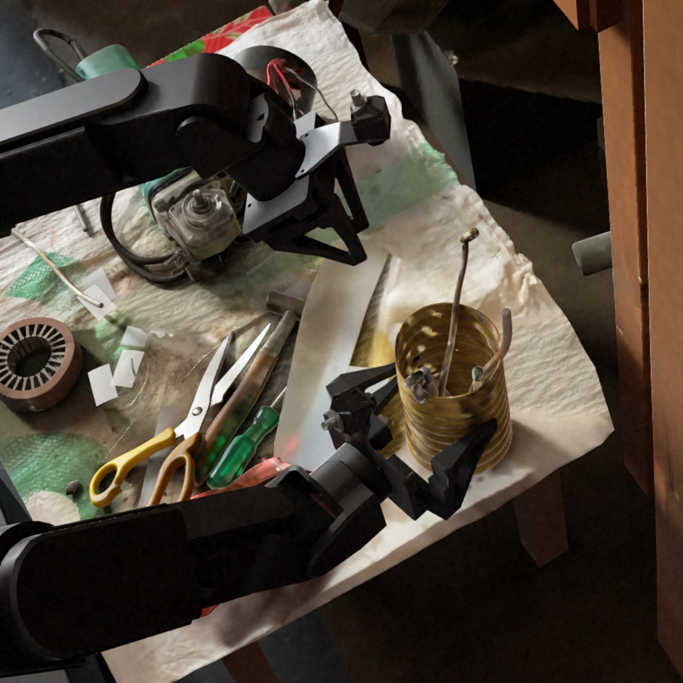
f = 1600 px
The distance between the lens and the green screwdriver @ (235, 465) is 4.6 ft.
The distance of the green screwdriver @ (235, 465) from the metal rod @ (470, 235) is about 1.0 ft.
In camera coordinates, the yellow handled scissors @ (188, 448) has a depth of 4.7 ft.
In camera coordinates, the wooden handled hammer @ (210, 439) has a depth of 4.7 ft.
